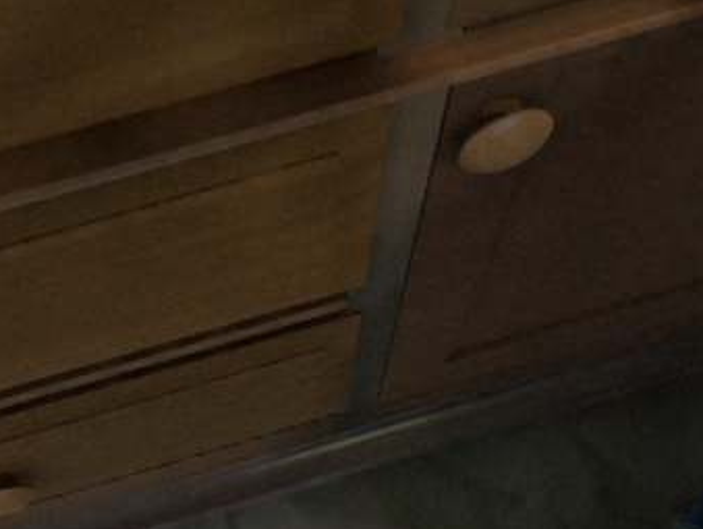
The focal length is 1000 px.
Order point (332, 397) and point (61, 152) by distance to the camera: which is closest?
Point (61, 152) is closest.
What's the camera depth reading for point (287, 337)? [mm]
Roughly 638 mm.
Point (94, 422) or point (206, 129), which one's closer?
Point (206, 129), by the look of it.
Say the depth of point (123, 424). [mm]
It's roughly 658 mm from the lens.
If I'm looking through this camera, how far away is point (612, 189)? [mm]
634 mm from the camera.
